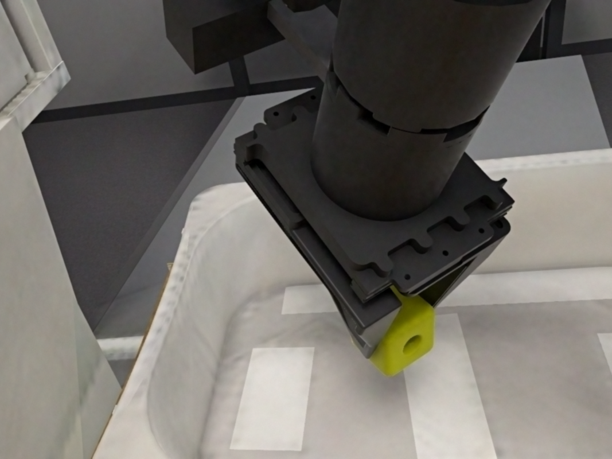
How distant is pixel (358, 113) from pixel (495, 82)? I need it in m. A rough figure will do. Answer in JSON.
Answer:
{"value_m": 0.04}
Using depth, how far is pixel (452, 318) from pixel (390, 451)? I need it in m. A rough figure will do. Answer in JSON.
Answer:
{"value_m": 0.13}
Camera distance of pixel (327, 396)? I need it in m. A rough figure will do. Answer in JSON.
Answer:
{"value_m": 0.44}
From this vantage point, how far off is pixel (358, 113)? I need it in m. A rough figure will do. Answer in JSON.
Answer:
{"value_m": 0.19}
